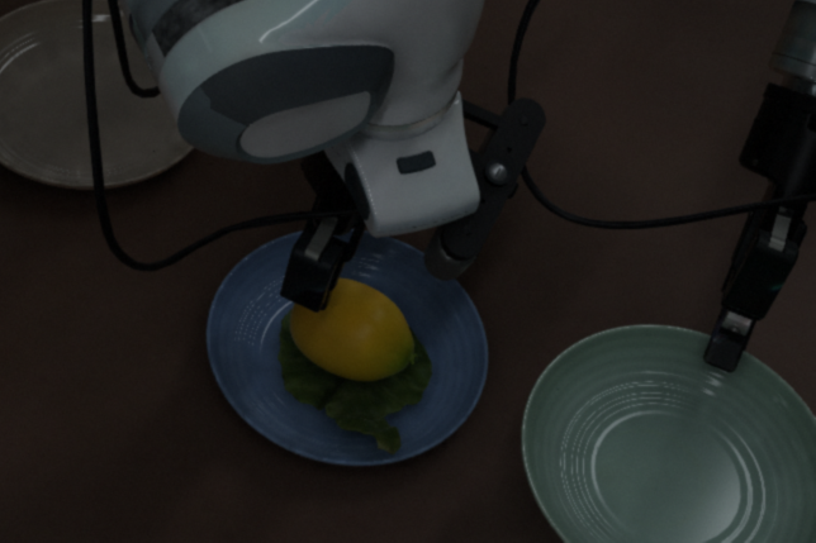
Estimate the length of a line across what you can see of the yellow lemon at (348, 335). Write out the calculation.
Physical span ≈ 7.1 cm
Opposite edges: (309, 358), (399, 308)
Span in pixels = √((399 − 309)² + (358 − 308)²) = 103 px
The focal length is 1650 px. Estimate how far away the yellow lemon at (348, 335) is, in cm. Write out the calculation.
Distance from the camera = focal length × physical span ÷ span in pixels = 1650 × 7.1 ÷ 103 = 113.7 cm
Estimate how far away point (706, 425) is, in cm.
106.0
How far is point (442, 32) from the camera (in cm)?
82.5
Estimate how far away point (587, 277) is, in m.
1.25
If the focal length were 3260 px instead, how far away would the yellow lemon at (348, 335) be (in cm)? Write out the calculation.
Distance from the camera = focal length × physical span ÷ span in pixels = 3260 × 7.1 ÷ 103 = 224.7 cm
